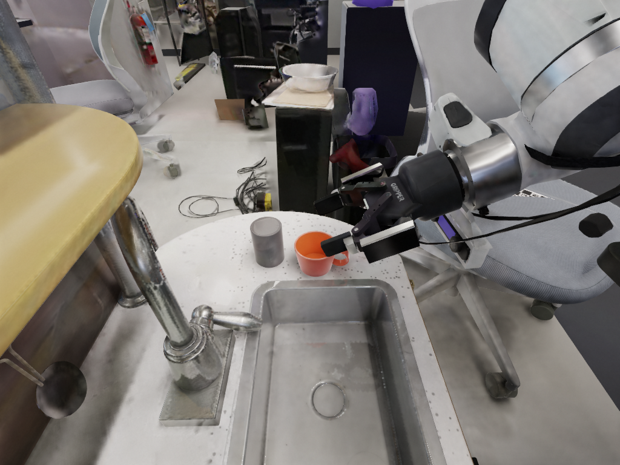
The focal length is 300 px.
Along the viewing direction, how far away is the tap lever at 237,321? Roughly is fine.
13 inches

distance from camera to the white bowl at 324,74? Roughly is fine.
47 inches

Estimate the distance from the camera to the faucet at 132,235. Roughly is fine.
8 inches

